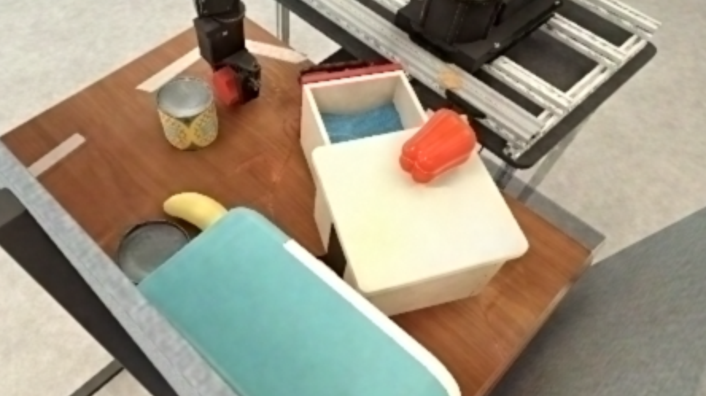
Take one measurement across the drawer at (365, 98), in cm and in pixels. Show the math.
Real size ~ 13.3 cm
Edge pixels: (297, 132), (406, 79)
Apparent size = sqrt((406 - 297)**2 + (132 - 79)**2) = 121 px
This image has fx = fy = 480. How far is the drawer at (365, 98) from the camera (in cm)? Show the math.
Distance = focal length * real size / apparent size = 480 * 13.3 / 121 = 52.8 cm
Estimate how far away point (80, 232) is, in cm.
17.7
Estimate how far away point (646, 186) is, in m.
1.399
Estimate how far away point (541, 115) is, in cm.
61.6
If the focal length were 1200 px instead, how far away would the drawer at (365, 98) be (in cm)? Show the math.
Distance = focal length * real size / apparent size = 1200 * 13.3 / 121 = 131.9 cm
